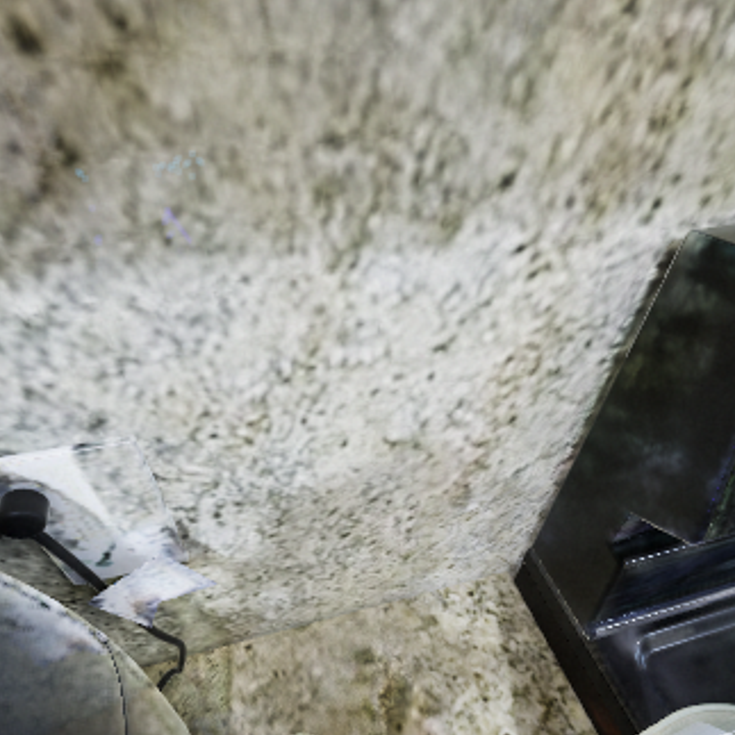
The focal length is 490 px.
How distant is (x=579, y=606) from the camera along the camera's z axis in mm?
356

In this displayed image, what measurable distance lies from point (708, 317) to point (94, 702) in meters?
0.328

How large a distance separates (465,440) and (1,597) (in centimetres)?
25.3

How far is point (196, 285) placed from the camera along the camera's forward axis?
205 millimetres

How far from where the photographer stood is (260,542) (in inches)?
12.43

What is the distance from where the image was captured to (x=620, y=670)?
0.333 meters

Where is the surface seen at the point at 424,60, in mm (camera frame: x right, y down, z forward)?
(18, -95, 188)

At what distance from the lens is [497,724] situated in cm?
34.5

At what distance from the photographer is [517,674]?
37.7 cm

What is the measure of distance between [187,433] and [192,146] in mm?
131

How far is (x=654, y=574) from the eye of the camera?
0.331m

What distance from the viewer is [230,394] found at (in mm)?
239

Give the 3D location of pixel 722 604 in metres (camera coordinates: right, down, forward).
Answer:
(0.284, 0.201, 0.378)

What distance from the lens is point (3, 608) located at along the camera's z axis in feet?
0.539

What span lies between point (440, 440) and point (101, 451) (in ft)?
0.629

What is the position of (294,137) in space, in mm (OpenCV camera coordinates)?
(-26, -72, 187)
